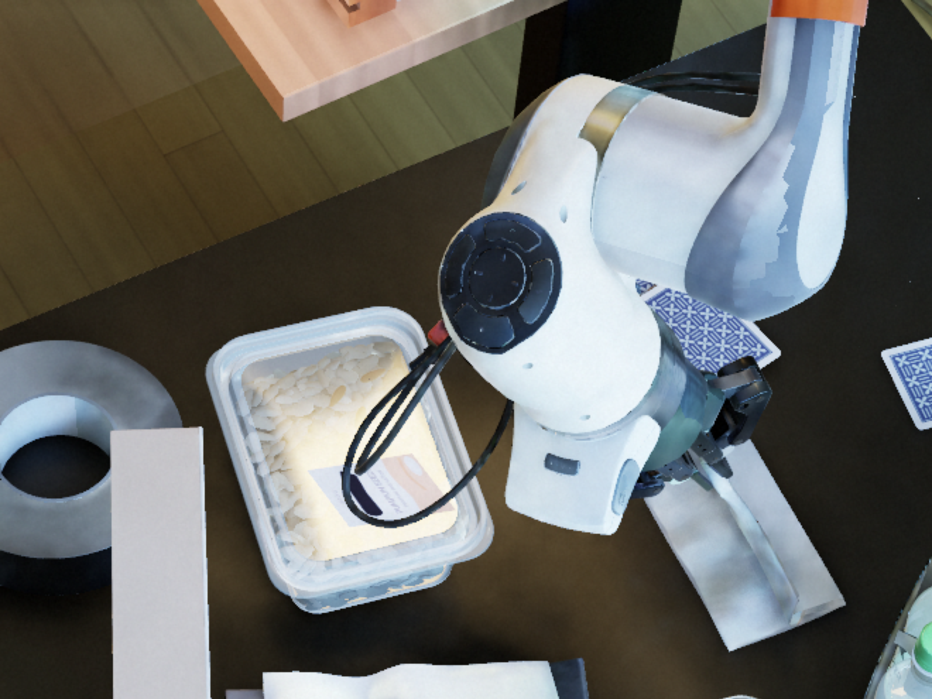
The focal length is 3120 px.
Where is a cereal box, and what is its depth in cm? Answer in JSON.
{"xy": [148, 561], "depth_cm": 156.5}
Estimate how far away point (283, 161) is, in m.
2.975
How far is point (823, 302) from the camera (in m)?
2.037
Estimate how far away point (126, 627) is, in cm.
154.4
